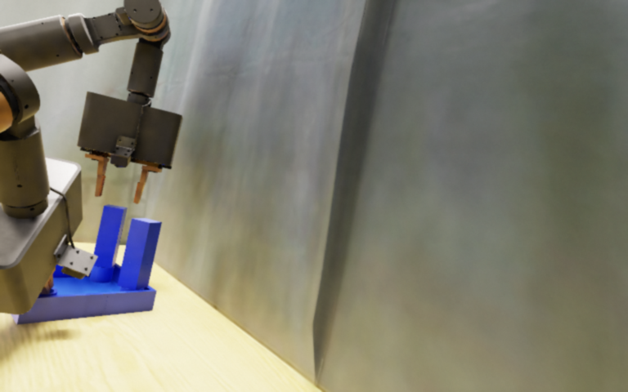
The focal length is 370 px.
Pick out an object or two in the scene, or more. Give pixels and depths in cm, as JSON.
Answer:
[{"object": "blue table leg", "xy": [107, 242], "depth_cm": 59.9}]

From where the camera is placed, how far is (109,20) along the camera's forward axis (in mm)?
558

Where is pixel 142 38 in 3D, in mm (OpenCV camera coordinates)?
(-280, -257, 607)

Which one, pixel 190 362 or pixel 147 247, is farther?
pixel 147 247

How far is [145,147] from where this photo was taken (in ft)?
1.977

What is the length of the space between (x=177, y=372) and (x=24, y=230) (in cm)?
20.5

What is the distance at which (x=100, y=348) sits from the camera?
41.0 cm

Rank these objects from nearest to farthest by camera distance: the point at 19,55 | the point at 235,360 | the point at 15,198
the point at 15,198 < the point at 235,360 < the point at 19,55

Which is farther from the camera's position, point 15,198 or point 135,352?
point 135,352

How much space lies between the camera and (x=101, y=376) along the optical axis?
0.360 metres

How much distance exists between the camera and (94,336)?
43.4 cm

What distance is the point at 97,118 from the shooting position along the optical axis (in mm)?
580

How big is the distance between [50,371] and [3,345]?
0.238 ft

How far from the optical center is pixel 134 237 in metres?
0.528

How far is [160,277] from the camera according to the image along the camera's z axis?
0.714 m

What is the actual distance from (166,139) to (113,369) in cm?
36.0

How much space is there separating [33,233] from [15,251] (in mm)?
22

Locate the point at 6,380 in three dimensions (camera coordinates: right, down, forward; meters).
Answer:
(-0.269, 0.161, 0.325)
